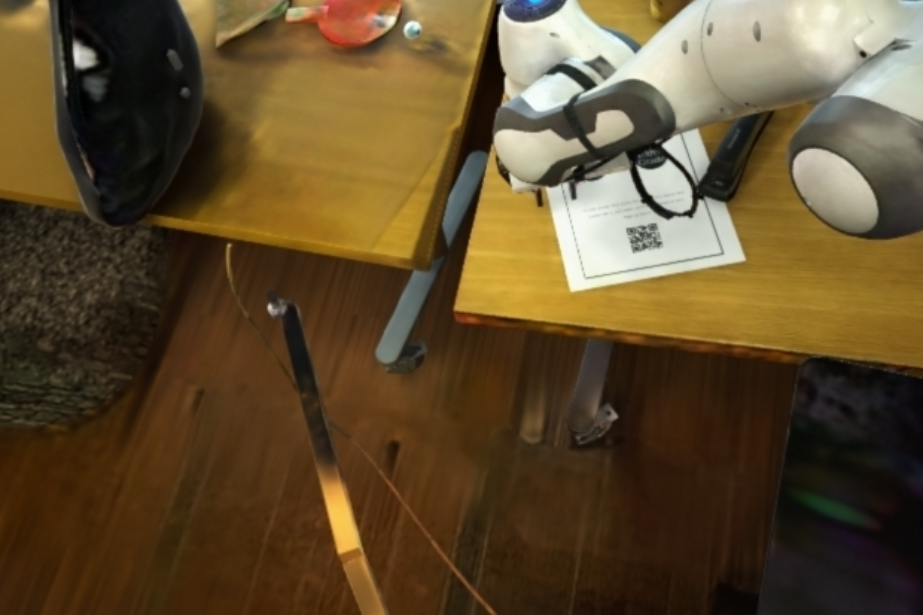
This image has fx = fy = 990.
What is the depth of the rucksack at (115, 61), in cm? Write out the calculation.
Real size ≈ 21.1 cm
Opposite edges: (52, 67), (199, 54)
Size in pixels = √((199 - 52)² + (67 - 54)²) = 148 px
Distance from the camera = focal length · real size / size in pixels = 990 · 21.1 / 148 = 141.1 cm
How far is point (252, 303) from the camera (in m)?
2.262
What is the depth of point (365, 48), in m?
1.561
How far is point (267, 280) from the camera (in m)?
2.286
